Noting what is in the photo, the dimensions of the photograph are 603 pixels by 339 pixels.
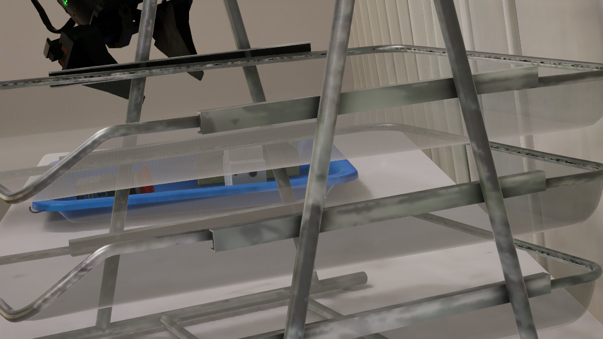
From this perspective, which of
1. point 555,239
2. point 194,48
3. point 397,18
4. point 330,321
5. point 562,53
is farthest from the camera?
point 397,18

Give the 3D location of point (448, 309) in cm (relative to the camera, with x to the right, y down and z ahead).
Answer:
(7.3, 6.9, 63.5)

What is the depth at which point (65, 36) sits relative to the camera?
1.20m

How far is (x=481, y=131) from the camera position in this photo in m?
0.62

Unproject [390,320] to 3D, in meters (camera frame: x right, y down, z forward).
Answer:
(0.043, 0.073, 0.622)

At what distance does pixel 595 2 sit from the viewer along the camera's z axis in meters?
0.87

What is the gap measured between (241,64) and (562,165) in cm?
23.3

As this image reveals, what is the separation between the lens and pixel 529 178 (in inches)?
25.47

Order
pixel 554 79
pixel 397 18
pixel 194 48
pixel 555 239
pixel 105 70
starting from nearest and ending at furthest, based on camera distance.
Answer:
1. pixel 554 79
2. pixel 105 70
3. pixel 555 239
4. pixel 194 48
5. pixel 397 18

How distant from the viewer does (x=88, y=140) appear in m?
0.55

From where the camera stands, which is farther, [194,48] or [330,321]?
[194,48]

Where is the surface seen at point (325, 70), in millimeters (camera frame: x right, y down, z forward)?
(11, -45, 587)

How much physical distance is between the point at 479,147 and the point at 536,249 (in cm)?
14.6

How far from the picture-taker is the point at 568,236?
0.95 meters

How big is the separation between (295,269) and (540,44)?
0.40 meters

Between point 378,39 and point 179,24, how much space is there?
2.878ft

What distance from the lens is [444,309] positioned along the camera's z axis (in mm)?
635

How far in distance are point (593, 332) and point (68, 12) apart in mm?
681

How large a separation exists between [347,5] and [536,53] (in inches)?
14.73

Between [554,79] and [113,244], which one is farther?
[554,79]

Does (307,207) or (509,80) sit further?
(509,80)

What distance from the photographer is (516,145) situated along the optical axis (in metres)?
1.09

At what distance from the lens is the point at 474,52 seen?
0.81 m
